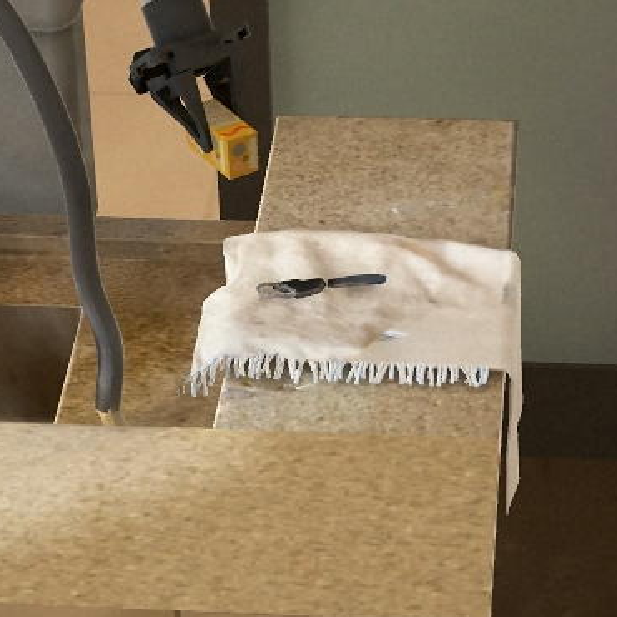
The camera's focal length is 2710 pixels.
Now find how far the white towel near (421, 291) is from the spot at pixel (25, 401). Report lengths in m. 0.52 meters.
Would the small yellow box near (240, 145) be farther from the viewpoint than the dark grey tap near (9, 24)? Yep.
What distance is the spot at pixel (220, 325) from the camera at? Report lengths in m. 2.31 meters.
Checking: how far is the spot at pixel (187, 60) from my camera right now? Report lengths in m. 2.45 meters.
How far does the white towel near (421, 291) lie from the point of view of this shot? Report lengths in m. 2.34 meters.
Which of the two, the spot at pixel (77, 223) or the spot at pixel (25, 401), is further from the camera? The spot at pixel (25, 401).
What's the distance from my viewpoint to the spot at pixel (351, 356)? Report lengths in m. 2.26 meters.
